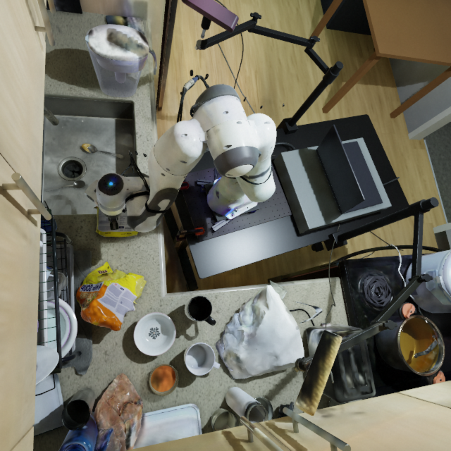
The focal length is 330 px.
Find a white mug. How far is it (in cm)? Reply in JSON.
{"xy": [199, 351], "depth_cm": 123.8}
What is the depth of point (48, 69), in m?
1.38
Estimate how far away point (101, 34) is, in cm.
118.9
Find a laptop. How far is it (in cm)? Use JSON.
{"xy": [342, 177], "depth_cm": 136.4}
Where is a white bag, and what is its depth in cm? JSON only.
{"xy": [270, 344], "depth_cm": 116.3}
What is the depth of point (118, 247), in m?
1.27
